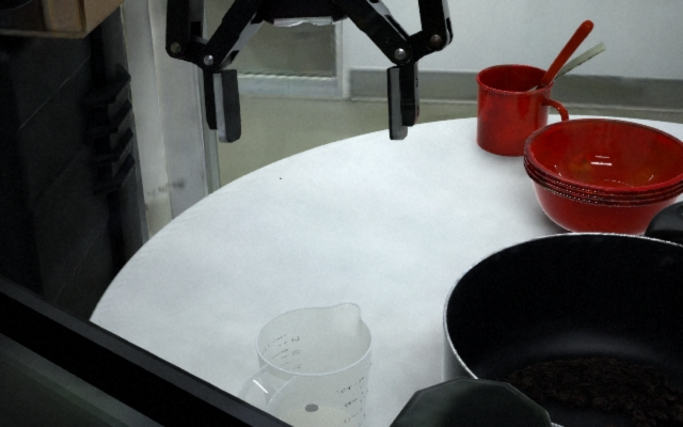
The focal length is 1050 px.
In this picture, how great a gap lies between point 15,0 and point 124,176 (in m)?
1.00

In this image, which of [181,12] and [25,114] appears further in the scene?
[25,114]

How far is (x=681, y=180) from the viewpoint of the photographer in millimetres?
973

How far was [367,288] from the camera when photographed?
0.94m

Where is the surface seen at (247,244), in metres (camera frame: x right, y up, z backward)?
(-0.091, -0.030, -1.015)

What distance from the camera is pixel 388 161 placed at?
117.0 cm

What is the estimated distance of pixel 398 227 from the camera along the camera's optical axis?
1040mm

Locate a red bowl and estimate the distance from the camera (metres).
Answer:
[594, 154], 1.089 metres

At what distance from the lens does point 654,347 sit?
2.740 ft

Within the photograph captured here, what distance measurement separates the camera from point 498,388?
0.541 ft

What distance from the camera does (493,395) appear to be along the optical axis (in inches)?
6.45

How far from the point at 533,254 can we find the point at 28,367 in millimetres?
630

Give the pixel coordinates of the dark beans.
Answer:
(635, 400)

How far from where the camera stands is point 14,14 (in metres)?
0.94

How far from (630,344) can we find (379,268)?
24.2 centimetres

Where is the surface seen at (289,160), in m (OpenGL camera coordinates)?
(-0.058, 0.059, -1.176)

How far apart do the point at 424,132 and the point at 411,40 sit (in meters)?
0.71

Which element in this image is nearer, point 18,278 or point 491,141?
point 18,278

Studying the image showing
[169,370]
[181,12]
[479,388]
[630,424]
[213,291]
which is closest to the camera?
[479,388]
